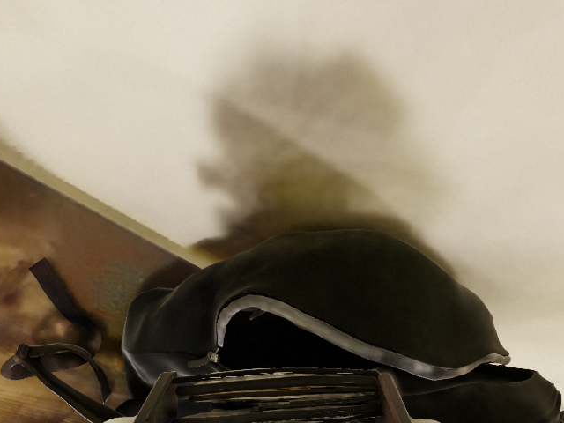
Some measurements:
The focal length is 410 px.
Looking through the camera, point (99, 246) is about 53.2 centimeters away.
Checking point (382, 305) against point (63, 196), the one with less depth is point (382, 305).
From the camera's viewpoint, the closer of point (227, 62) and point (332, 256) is point (227, 62).
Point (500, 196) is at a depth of 32.7 centimeters.
